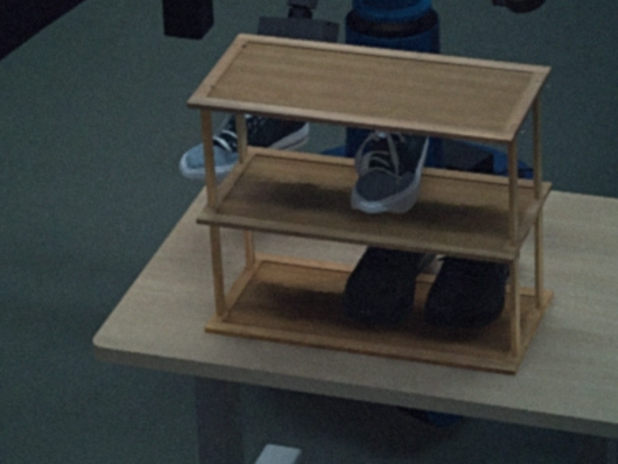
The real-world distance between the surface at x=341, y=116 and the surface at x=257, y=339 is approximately 0.40 meters.
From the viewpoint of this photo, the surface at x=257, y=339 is 4.19 meters away.
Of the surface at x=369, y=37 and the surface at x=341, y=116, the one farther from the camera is the surface at x=369, y=37.
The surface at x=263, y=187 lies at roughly 4.20 meters from the camera.
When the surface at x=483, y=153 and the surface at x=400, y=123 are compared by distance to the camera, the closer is the surface at x=400, y=123.
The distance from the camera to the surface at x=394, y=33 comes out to 4.88 meters.
